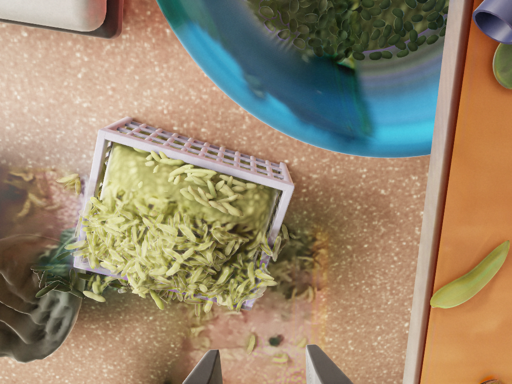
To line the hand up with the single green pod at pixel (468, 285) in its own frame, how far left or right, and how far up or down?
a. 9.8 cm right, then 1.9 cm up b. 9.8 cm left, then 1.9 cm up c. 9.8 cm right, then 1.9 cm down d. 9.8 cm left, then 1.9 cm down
c
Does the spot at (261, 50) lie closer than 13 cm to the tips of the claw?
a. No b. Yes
a
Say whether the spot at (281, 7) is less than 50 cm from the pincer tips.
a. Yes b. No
a
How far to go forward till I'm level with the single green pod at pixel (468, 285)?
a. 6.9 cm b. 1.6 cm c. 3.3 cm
a
